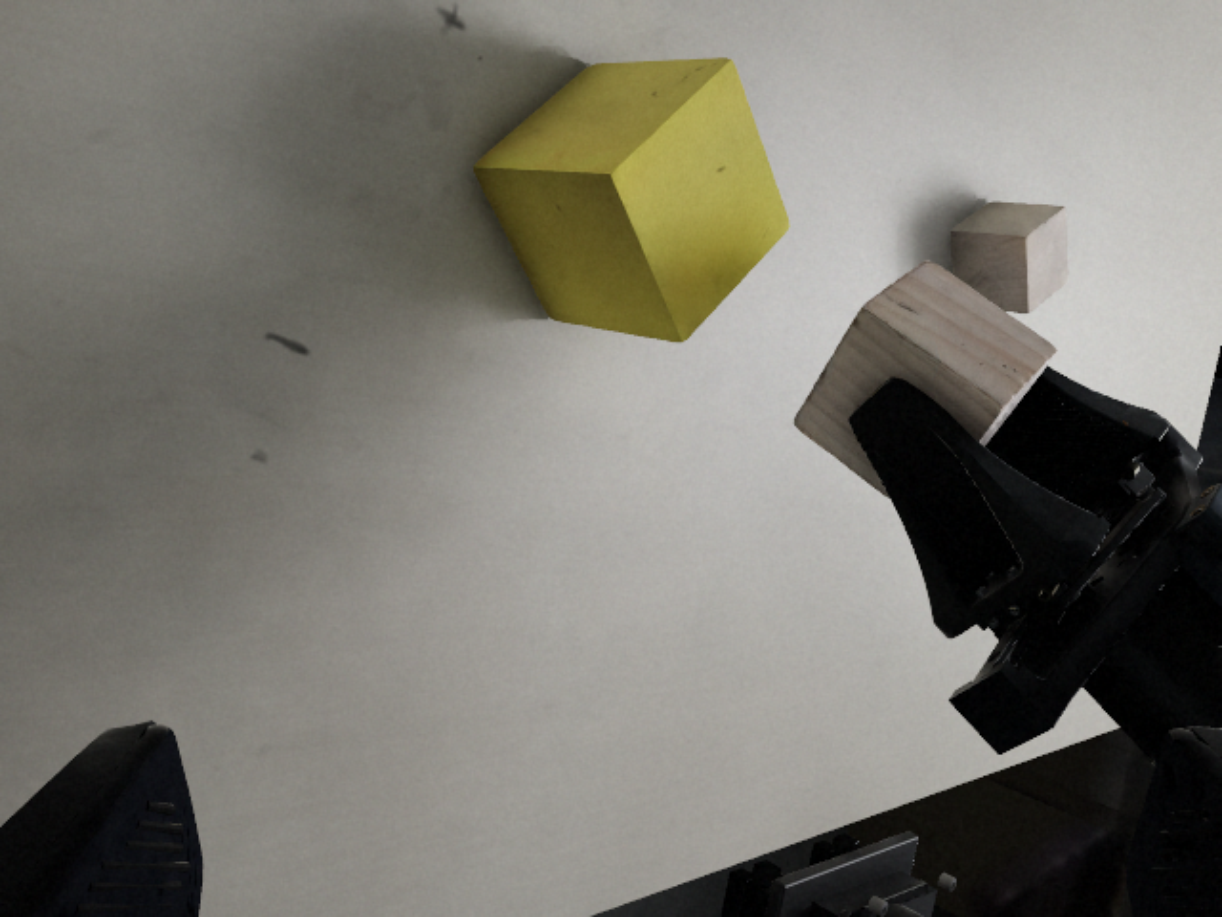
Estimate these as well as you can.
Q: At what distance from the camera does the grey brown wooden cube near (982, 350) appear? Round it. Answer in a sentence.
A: The camera is 0.34 meters from the grey brown wooden cube near (982, 350).
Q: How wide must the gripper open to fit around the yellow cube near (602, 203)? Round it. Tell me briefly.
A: About 0.08 meters across.
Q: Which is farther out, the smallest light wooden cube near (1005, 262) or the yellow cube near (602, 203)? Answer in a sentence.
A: The smallest light wooden cube is deeper.
